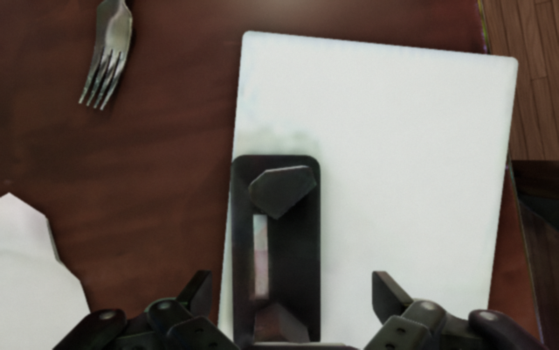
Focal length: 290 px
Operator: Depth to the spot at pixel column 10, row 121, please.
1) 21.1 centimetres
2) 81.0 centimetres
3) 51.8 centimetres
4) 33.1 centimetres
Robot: 1
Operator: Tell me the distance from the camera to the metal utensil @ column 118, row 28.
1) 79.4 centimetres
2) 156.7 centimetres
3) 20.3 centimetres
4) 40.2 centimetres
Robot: 3
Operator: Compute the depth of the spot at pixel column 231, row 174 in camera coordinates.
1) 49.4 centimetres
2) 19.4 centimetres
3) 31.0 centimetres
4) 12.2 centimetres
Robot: 2
